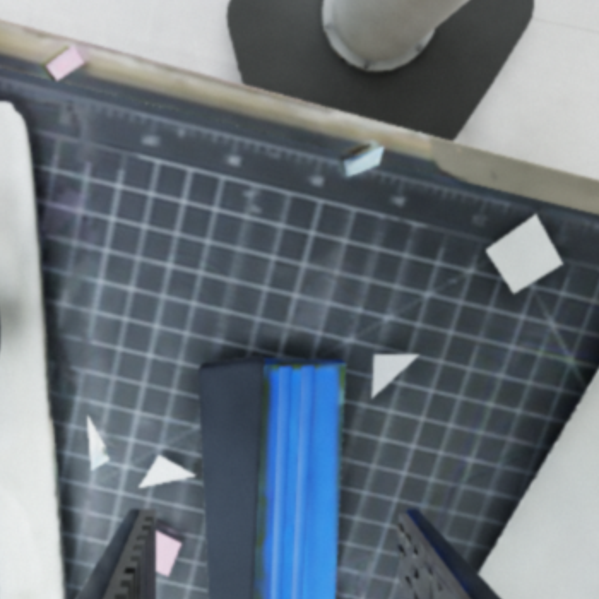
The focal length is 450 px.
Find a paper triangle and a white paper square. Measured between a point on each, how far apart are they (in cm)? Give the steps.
Paper triangle: pixel (392, 361), depth ≈ 14.1 cm
White paper square: pixel (515, 255), depth ≈ 13.5 cm
Offset across the image ≈ 4.8 cm
Depth offset = 14.1 - 13.5 = 0.6 cm
Distance = √(offset across the image² + depth offset²) = √(4.8² + 0.6²) = 4.8 cm
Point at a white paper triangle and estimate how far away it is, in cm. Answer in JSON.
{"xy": [166, 468], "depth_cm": 14.8}
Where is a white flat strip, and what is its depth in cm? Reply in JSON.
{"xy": [2, 151], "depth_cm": 13.1}
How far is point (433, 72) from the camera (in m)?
0.860
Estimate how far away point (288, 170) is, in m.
0.135
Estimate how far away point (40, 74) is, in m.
0.134
